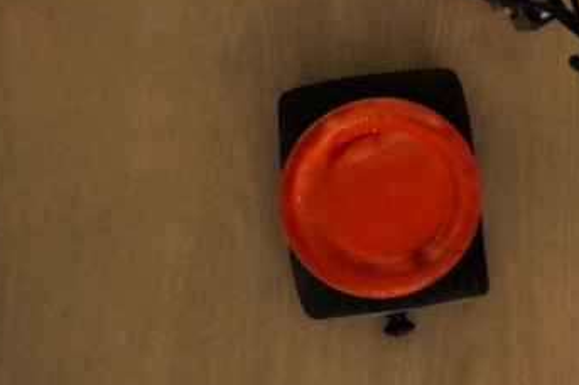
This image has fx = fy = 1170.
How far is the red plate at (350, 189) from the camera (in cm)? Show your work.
Real span: about 14.2 cm
Opposite edges: (278, 197), (482, 197)
Span in the image = 482 - 278 = 204 px
Depth = focal length * real span / span in the image = 1170 * 14.2 / 204 = 81.4 cm
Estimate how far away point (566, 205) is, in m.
0.913
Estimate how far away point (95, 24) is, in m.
0.911
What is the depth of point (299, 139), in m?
0.823
